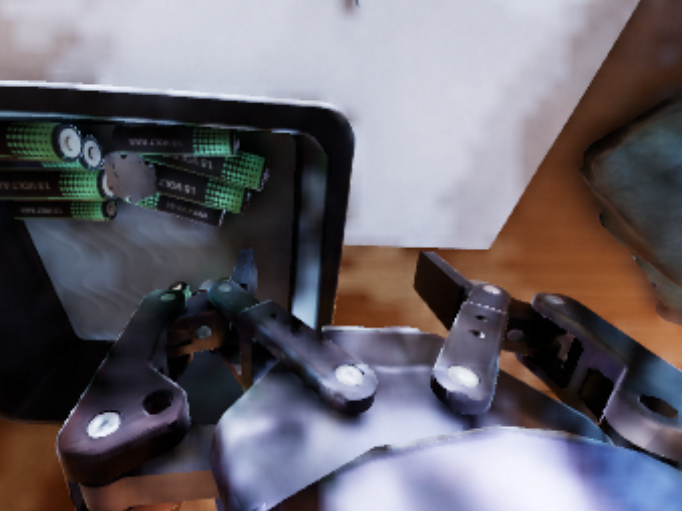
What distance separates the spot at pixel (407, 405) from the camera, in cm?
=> It's roughly 7.4 cm from the lens.
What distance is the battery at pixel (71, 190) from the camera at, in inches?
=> Somewhere near 4.3 in.
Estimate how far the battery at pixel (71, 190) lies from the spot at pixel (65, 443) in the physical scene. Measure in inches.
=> About 4.3 in, straight-line.
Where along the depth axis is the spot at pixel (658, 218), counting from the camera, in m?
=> The depth is 0.151 m.
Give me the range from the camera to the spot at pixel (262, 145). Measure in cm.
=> The depth is 12.8 cm.
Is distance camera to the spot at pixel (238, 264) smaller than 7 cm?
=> no
